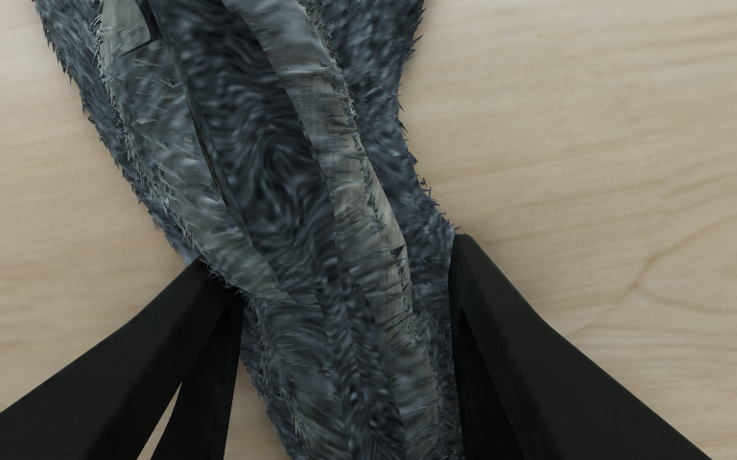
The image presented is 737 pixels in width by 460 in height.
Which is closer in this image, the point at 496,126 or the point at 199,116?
the point at 199,116

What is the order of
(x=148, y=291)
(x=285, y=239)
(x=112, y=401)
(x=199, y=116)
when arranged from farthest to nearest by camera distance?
(x=148, y=291)
(x=285, y=239)
(x=199, y=116)
(x=112, y=401)

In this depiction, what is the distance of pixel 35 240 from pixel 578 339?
0.128 meters

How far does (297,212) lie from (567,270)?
6.3cm

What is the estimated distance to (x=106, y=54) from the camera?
0.081 metres

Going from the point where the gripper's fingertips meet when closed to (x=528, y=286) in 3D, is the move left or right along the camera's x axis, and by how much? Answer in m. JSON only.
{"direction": "right", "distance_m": 0.042}

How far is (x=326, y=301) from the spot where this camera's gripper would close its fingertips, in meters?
0.011

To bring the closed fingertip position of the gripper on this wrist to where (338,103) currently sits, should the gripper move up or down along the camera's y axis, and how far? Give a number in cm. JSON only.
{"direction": "up", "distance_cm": 2.3}

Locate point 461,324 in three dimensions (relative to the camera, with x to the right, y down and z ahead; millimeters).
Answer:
(18, 18, 105)

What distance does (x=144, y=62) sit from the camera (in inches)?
2.91

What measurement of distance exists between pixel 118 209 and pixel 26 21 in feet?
0.141

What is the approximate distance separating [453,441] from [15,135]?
114 mm

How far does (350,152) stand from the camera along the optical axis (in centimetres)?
7.9

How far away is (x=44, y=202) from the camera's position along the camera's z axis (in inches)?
4.85

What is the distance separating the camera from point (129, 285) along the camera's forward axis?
127 millimetres

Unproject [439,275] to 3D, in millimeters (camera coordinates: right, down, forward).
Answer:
(16, 10, 119)

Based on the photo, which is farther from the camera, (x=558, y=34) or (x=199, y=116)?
(x=558, y=34)

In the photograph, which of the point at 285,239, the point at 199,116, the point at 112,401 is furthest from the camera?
the point at 285,239

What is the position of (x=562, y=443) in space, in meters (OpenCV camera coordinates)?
(0.020, 0.022, 0.057)

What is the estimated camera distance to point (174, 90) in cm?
7.4

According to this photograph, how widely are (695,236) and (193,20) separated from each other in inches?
4.49

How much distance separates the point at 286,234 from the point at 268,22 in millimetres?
45

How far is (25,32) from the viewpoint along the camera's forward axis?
11.5 cm

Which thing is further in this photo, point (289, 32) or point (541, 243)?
point (541, 243)

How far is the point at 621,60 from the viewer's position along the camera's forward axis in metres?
0.116

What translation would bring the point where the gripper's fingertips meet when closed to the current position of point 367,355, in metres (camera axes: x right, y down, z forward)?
(0.004, 0.022, 0.003)

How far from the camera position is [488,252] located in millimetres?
125
